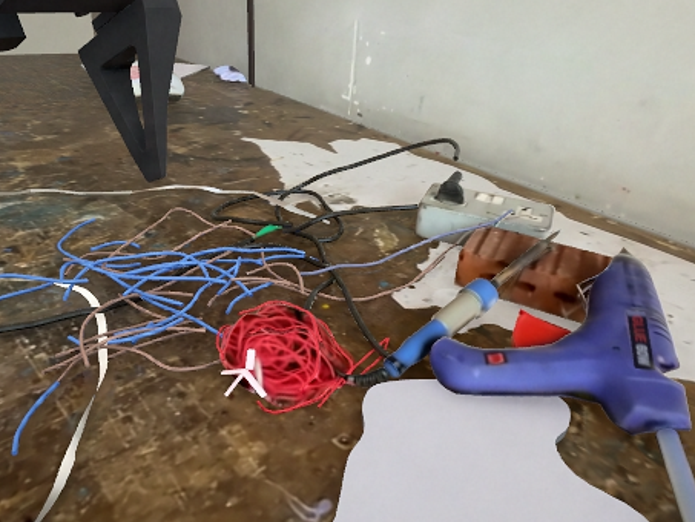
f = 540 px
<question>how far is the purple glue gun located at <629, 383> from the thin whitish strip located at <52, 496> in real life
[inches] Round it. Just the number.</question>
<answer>13</answer>
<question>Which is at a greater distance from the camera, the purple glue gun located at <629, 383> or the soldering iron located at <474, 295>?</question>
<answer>soldering iron</answer>
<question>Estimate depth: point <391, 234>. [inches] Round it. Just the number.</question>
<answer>24</answer>
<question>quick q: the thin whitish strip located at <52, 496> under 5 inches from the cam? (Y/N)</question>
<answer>N.</answer>
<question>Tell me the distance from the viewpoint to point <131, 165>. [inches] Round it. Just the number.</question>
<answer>29</answer>
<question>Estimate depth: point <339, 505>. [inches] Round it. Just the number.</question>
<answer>11</answer>
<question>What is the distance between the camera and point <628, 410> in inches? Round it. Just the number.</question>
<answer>13</answer>
